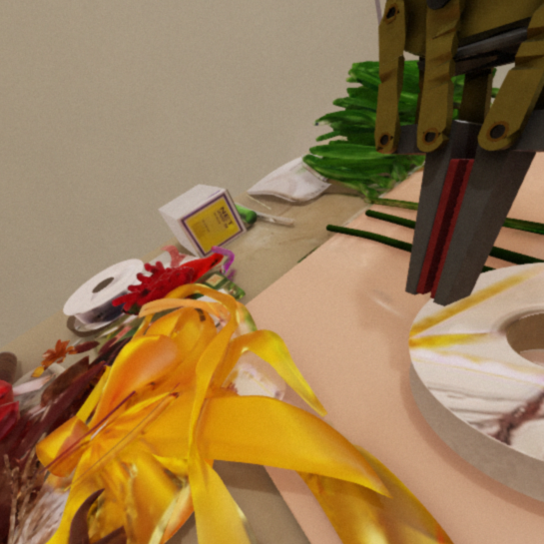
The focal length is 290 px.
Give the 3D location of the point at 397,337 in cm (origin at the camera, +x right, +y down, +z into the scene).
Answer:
(8.1, 4.5, 19.3)

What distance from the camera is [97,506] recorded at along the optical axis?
14.2 centimetres

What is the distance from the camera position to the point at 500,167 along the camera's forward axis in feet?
0.348

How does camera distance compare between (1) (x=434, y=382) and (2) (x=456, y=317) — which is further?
(2) (x=456, y=317)

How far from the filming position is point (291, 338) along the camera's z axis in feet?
0.738

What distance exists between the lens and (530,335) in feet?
0.478

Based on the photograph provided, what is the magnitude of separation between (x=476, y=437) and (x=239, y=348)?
5.39 inches

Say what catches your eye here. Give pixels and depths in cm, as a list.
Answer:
- small white box (198, 234): 39.0 cm
- green leaf (325, 119): 40.5 cm

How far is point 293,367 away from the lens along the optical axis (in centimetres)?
17.5

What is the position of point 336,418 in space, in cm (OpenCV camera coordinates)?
(3.6, 8.6, 16.2)

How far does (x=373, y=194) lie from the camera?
35.8 centimetres

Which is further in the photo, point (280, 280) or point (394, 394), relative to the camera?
point (280, 280)

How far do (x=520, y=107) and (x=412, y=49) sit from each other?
5.0 cm

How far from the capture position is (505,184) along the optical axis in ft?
0.368

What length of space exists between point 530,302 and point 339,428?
0.112 metres

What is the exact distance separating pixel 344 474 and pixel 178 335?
6.24 inches

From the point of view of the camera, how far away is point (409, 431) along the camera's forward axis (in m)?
0.145

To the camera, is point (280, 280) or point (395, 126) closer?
point (395, 126)
